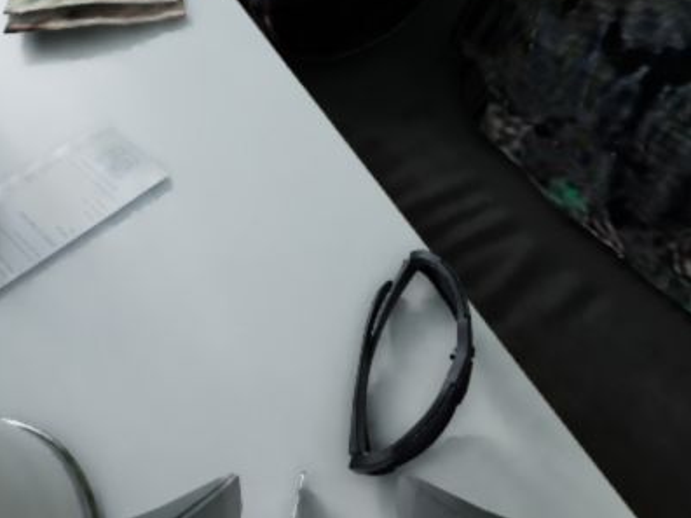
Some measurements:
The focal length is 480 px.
> farther from camera: the spot at pixel x=564, y=231 than the sunglasses seen at x=459, y=367?
[1] No [2] Yes
[2]
> How far back from the lens is the spot at pixel x=475, y=53?
[1] 447 millimetres [2] 176 millimetres [3] 712 millimetres [4] 280 millimetres
[3]
> Find the distance between the till receipt seen at x=60, y=182 and the sunglasses seen at x=459, y=367.
[1] 310 millimetres [2] 183 millimetres
[1]
> The till receipt seen at x=60, y=182 is how far from the camera?
[1] 345 millimetres [2] 1251 millimetres [3] 181 millimetres [4] 656 millimetres
[1]
> how far is it the spot at pixel x=388, y=384 to the spot at pixel x=238, y=231
[1] 46 millimetres [2] 147 millimetres [3] 82 millimetres [4] 262 millimetres
[2]
> The spot at pixel x=175, y=232 vs the spot at pixel x=388, y=384: how much deeper into the scene is the first?
[1] 89 millimetres [2] 26 millimetres [3] 14 millimetres [4] 48 millimetres
[4]
> I'm checking: the spot at pixel x=238, y=231 further than 770 millimetres from the camera?
[1] Yes [2] No
[2]
> Tell me the distance from the viewpoint to the spot at pixel x=47, y=508.
[1] 832 millimetres [2] 402 millimetres [3] 1725 millimetres [4] 194 millimetres
[4]
